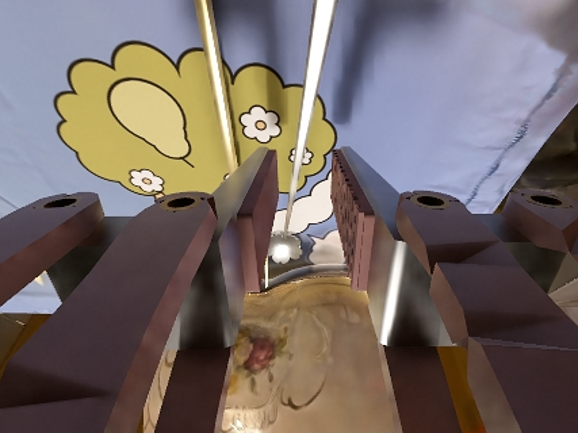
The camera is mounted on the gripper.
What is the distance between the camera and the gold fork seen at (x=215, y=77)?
10.7 centimeters.
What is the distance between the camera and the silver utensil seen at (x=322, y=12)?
9.2 centimeters.
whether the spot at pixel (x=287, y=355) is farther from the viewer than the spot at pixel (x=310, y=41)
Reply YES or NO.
YES.
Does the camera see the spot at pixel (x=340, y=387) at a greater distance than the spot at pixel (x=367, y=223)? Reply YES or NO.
YES.
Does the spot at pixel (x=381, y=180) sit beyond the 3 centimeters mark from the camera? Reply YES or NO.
YES.
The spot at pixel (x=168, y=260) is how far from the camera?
3.1 centimeters.
